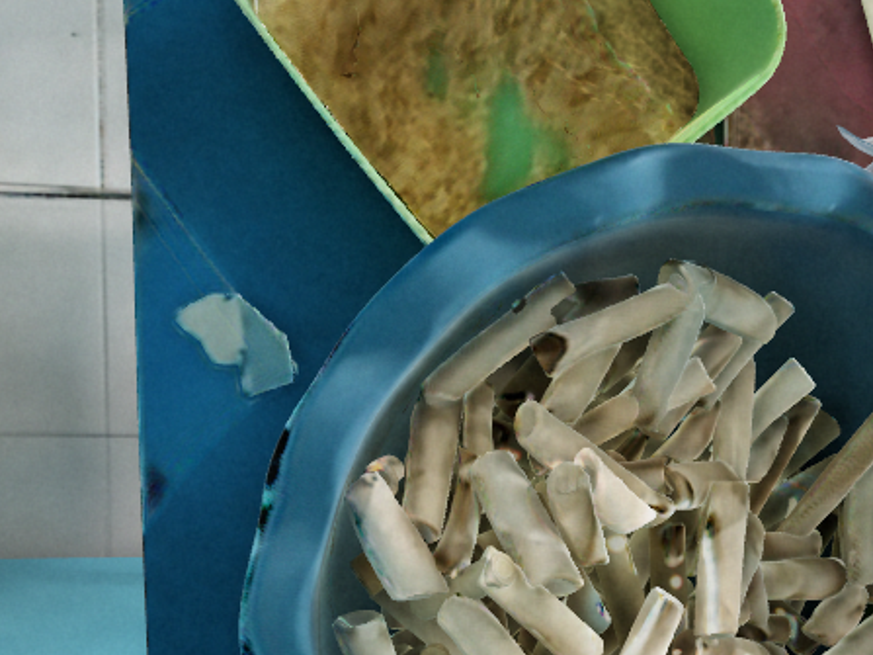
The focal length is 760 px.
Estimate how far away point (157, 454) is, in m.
0.261
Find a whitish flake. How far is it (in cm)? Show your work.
Pixel: (268, 364)
Opposite edges: (202, 299), (282, 384)
Size in pixels = sqrt((282 - 202)^2 + (384 - 299)^2) = 117 px
Physical size ≈ 3.9 cm
Distance = focal length * physical size / size in pixels = 760 * 3.9 / 117 = 25.3 cm
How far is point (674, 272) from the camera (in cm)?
19.5
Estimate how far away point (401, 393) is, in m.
0.199
